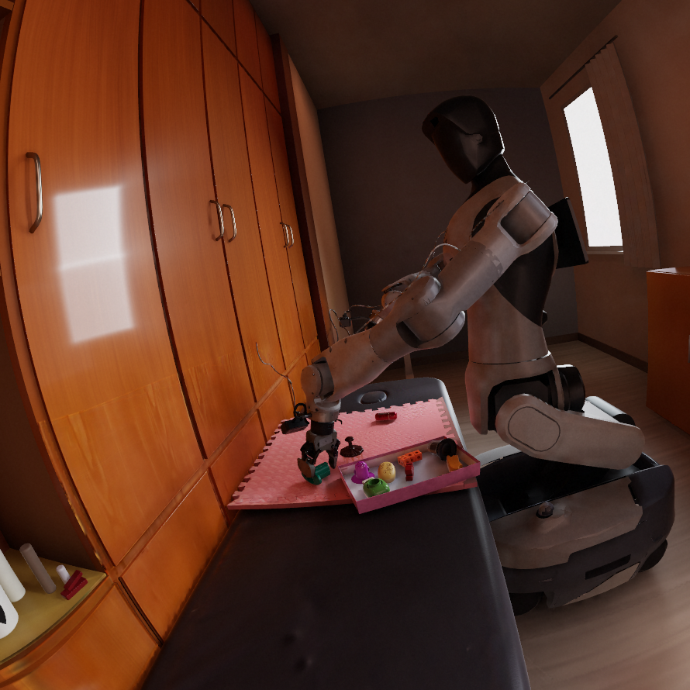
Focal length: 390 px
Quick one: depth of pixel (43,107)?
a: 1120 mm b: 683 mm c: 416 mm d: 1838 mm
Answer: c
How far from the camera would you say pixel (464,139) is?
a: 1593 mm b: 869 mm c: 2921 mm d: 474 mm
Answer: b
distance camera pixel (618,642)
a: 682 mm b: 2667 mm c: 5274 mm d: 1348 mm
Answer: a
